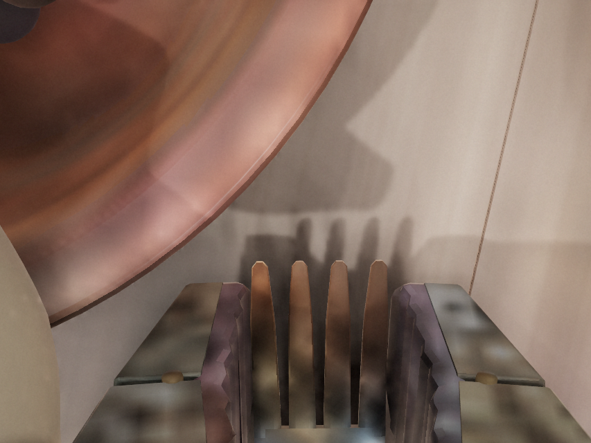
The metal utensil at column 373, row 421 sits 0.163 meters from the camera.
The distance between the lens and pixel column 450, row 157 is 0.170 meters.
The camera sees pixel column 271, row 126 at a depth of 0.102 meters.
